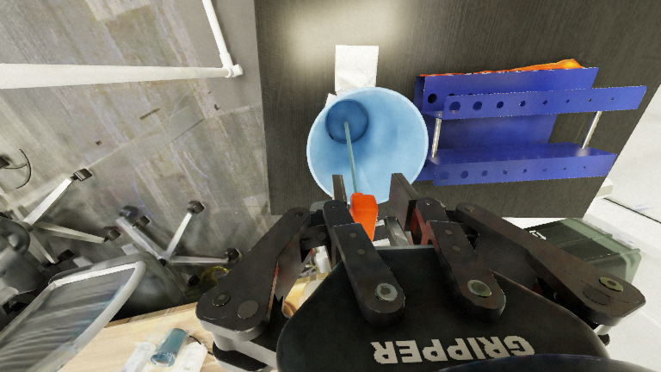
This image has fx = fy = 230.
**Work out how much the end effector should move sideways and vertically to point at the point at (634, 22).
A: 32.5 cm right, 12.7 cm down
B: 32.5 cm left, 12.7 cm down
C: 32.5 cm left, 12.7 cm up
D: 32.5 cm right, 12.7 cm up**
D

**how far is the blue tool holder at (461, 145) away from the gripper tips
A: 44.7 cm
B: 22.1 cm**
B

**What is the up/down distance the TCP must travel in the tool frame to align with the point at (526, 96)?
A: 5.5 cm up
B: 5.5 cm down**
A

**Fingertips: closer than 16 cm to the point at (653, 46)?
A: Yes
B: No**
B

**What's the approach distance from the fingertips to the point at (634, 22)?
A: 15.5 cm
B: 6.7 cm
C: 10.2 cm
D: 4.4 cm**
A

**Is the point at (526, 96) positioned to the left or right of the gripper in this frame?
A: left
B: right**
B

